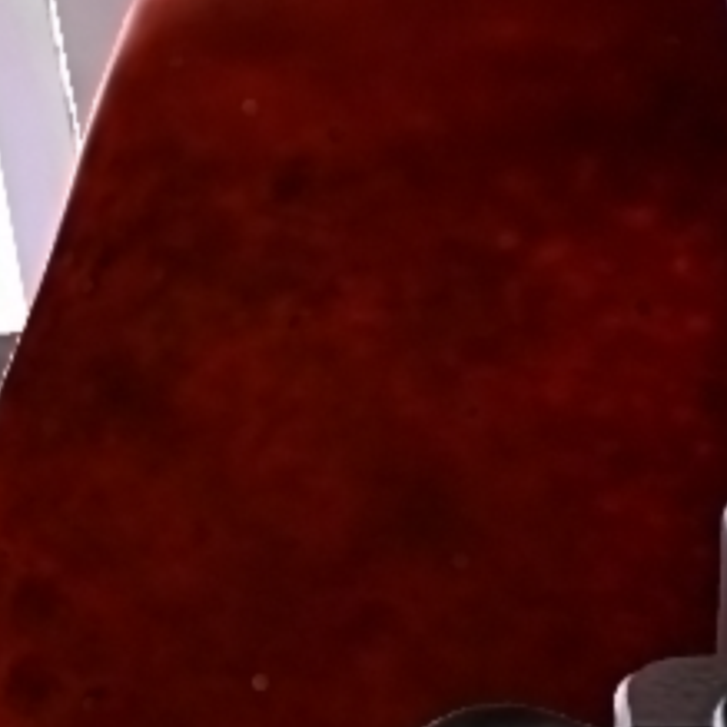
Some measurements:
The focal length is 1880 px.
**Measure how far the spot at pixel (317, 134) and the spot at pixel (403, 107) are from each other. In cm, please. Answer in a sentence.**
It's about 0.9 cm.

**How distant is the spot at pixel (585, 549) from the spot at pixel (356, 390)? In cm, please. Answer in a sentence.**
The distance is about 2.7 cm.

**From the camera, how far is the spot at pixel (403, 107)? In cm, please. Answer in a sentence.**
It's 18.6 cm away.

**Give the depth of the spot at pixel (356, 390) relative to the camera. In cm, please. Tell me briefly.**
About 18.3 cm from the camera.

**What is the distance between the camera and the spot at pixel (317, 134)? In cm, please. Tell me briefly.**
Depth: 18.6 cm.

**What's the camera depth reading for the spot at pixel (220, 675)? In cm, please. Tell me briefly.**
Roughly 19.1 cm.

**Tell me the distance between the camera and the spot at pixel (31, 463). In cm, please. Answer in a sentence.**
The camera is 19.4 cm from the spot at pixel (31, 463).

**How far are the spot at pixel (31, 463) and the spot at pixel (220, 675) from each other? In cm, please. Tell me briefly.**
Around 2.9 cm.

